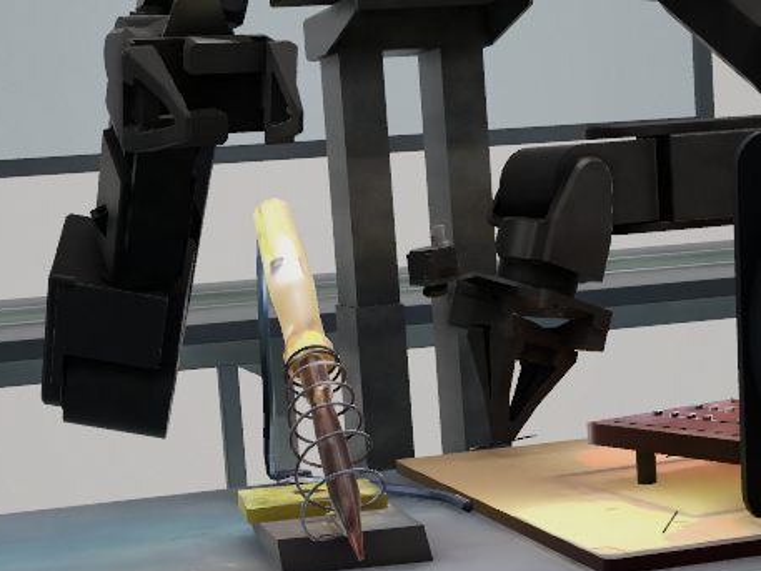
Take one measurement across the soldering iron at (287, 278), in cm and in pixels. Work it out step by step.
Physical size ≈ 2.6 cm
Edges: (268, 284), (311, 272)
Apparent size = sqrt((311 - 268)^2 + (284 - 272)^2) = 45 px
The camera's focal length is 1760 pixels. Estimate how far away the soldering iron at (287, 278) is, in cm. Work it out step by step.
Distance = focal length * physical size / apparent size = 1760 * 2.6 / 45 = 101.7 cm
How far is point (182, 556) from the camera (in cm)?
98.9
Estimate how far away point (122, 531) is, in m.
1.08
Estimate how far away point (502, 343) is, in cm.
118.5
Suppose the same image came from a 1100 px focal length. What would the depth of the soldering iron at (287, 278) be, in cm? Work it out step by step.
Distance = focal length * physical size / apparent size = 1100 * 2.6 / 45 = 63.6 cm
